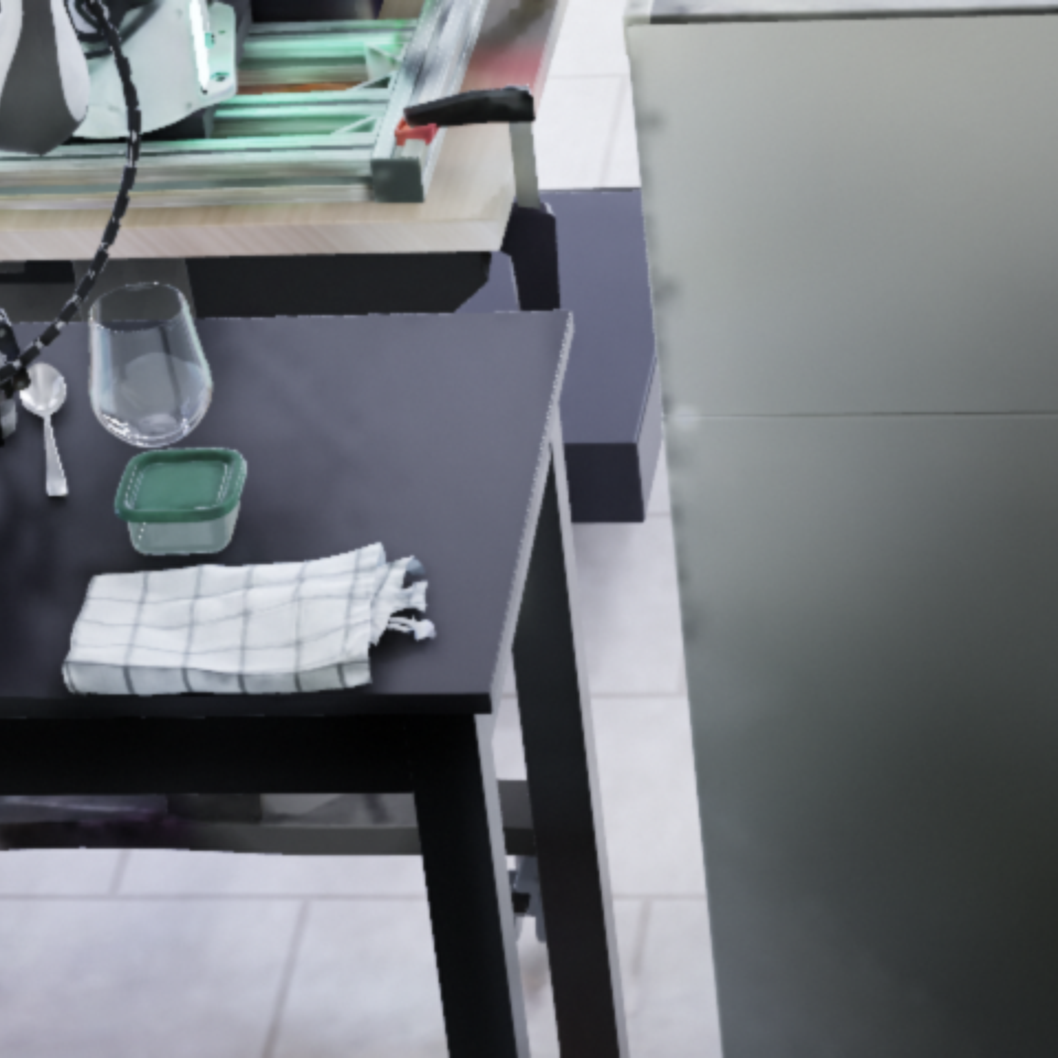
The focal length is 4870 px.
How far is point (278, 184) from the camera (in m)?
3.894
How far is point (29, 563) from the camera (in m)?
3.476
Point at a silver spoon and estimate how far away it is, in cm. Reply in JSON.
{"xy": [49, 391], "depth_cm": 366.4}
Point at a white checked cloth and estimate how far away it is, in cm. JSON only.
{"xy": [133, 618], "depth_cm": 337.7}
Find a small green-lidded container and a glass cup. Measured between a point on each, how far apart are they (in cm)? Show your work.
Small green-lidded container: pixel (192, 541), depth ≈ 345.1 cm
Glass cup: pixel (166, 353), depth ≈ 353.1 cm
Offset in the image plane ≈ 13.7 cm
Depth offset = 353.1 - 345.1 = 8.0 cm
Distance = √(offset in the image plane² + depth offset²) = √(13.7² + 8.0²) = 15.9 cm
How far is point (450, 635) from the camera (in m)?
3.340
